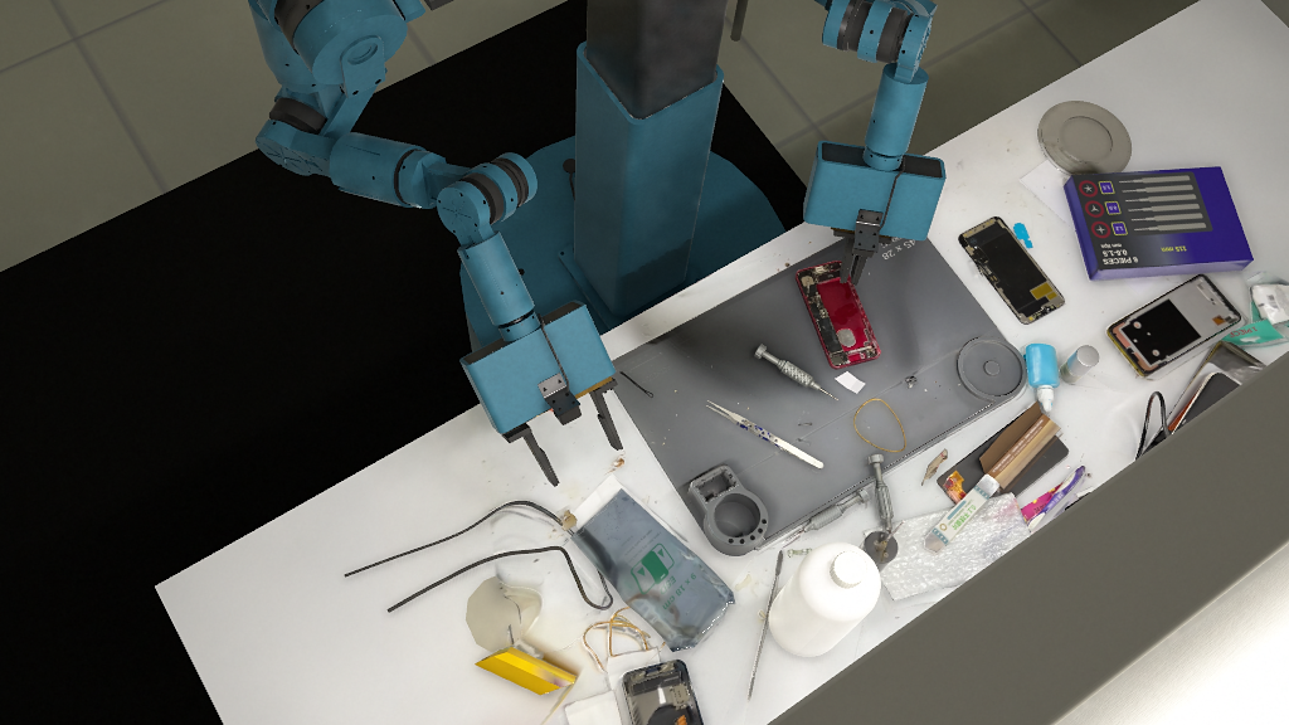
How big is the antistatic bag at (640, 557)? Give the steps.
Actual size ≈ 20.2 cm
Opposite edges: (584, 499), (709, 628)
Size in pixels = √((709 - 584)² + (628 - 499)²) = 180 px
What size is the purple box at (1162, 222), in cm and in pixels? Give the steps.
Actual size ≈ 21.0 cm
Opposite edges: (1075, 228), (1238, 217)
Size in pixels = √((1238 - 1075)² + (228 - 217)²) = 163 px
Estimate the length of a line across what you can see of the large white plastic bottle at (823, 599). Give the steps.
Actual size ≈ 7.9 cm
Opposite edges: (795, 571), (852, 627)
Size in pixels = √((852 - 795)² + (627 - 571)²) = 80 px
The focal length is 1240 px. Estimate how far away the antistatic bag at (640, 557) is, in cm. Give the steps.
Depth = focal length × actual size / size in pixels = 1240 × 20.2 / 180 = 139.2 cm
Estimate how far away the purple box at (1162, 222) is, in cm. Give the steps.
Depth = focal length × actual size / size in pixels = 1240 × 21.0 / 163 = 159.8 cm
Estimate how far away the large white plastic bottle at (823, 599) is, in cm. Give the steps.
Depth = focal length × actual size / size in pixels = 1240 × 7.9 / 80 = 122.5 cm
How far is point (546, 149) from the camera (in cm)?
215.2
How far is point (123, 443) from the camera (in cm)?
217.9
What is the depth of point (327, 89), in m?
1.391
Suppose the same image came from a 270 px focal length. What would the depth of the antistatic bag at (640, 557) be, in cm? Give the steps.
Depth = focal length × actual size / size in pixels = 270 × 20.2 / 180 = 30.3 cm
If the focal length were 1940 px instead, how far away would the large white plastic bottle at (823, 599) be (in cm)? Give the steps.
Depth = focal length × actual size / size in pixels = 1940 × 7.9 / 80 = 191.6 cm
